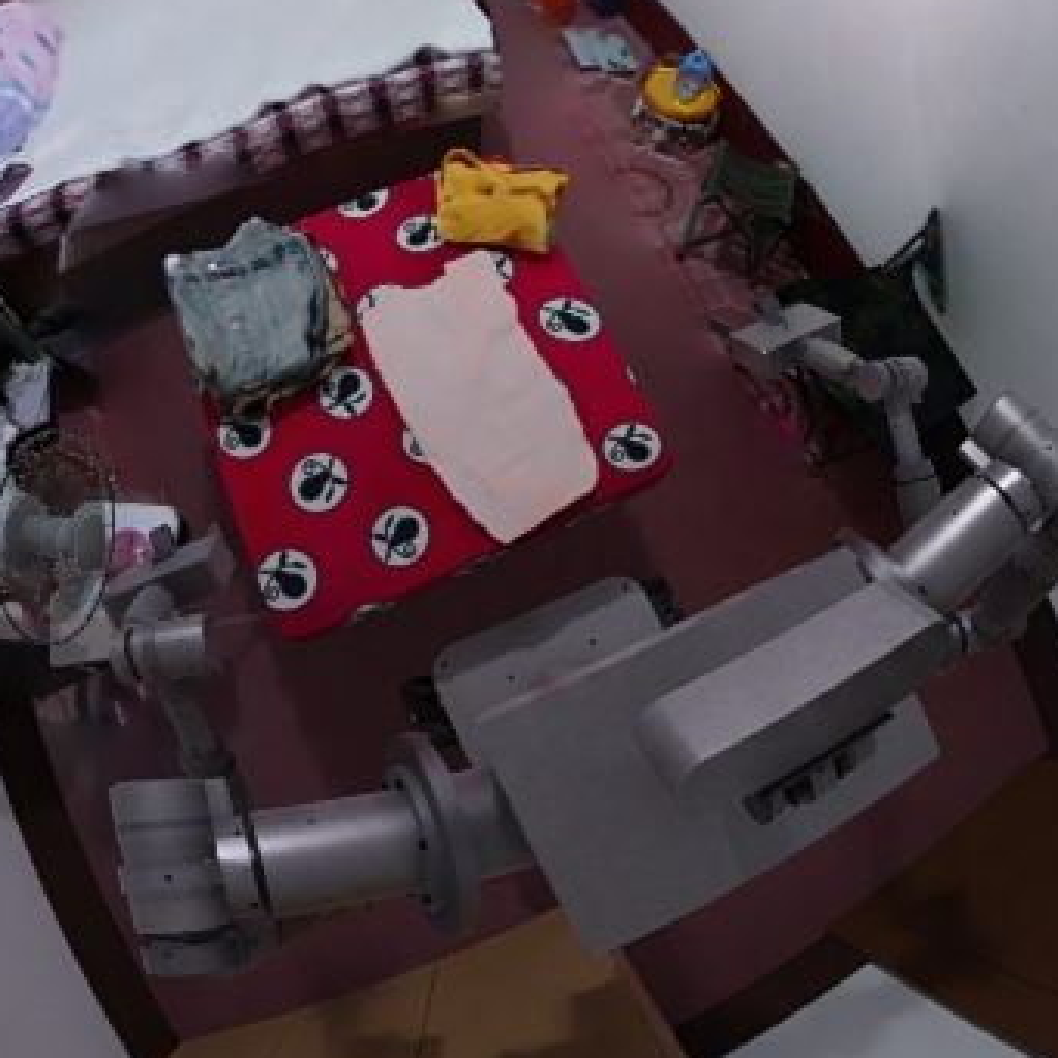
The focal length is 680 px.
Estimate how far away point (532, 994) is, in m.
1.010
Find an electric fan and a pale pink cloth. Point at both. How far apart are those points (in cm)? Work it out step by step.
Electric fan: pixel (51, 566), depth ~ 82.4 cm
Pale pink cloth: pixel (491, 463), depth ~ 123.4 cm
Offset across the image ~ 67.0 cm
Depth offset = 123.4 - 82.4 = 41.0 cm
Total distance = sqrt(offset across the image**2 + depth offset**2) = sqrt(67.0**2 + 41.0**2) = 78.5 cm
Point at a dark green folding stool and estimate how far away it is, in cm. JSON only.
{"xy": [755, 175], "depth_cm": 188.1}
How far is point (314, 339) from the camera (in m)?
1.208
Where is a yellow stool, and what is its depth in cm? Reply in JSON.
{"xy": [662, 88], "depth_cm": 206.4}
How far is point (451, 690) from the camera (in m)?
1.350
